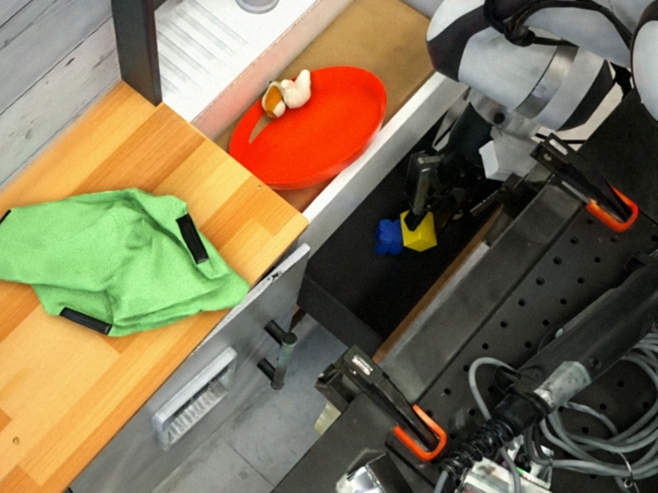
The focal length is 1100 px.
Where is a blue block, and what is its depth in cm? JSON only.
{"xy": [384, 232], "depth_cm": 145.1}
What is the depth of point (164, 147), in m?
1.123
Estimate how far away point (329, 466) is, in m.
0.872
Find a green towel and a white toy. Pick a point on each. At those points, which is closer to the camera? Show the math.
Green towel: pixel (112, 293), depth ≈ 103.7 cm
White toy: pixel (274, 105), depth ≈ 123.5 cm
Comparison: 103.7 < 123.5
Closer: green towel
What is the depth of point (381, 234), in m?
1.450
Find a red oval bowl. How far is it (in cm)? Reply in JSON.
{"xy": [347, 115], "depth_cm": 120.2}
